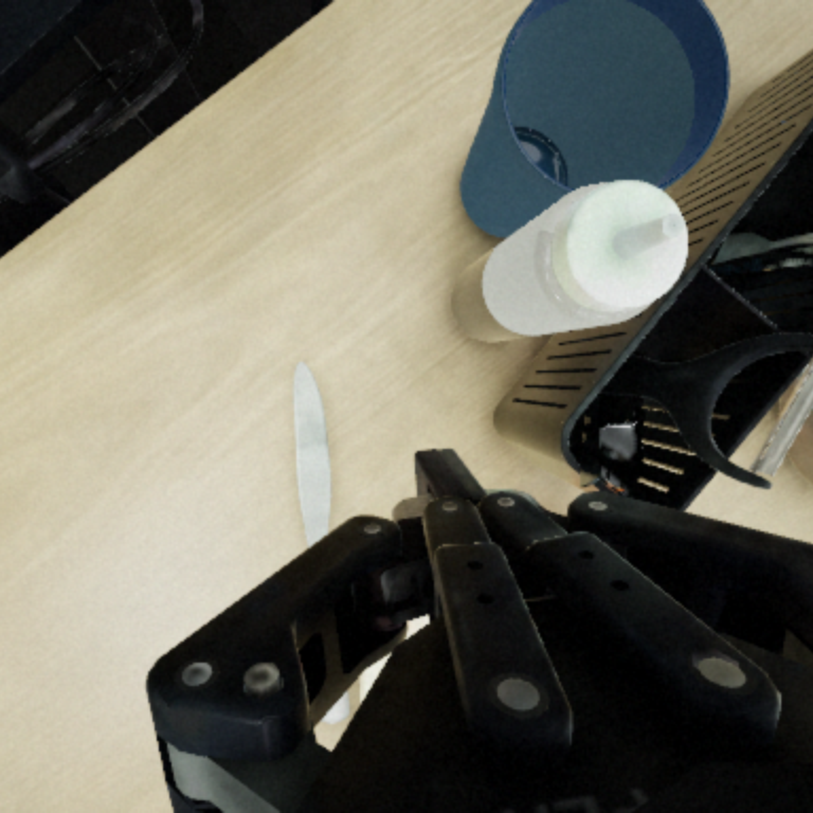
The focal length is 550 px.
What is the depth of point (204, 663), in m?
0.081
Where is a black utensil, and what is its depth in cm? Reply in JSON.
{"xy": [708, 373], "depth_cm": 23.0}
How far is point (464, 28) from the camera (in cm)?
31.5
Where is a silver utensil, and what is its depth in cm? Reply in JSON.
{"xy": [320, 481], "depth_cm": 33.0}
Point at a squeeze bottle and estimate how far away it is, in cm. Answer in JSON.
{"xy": [513, 267], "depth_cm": 21.0}
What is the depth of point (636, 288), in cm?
17.4
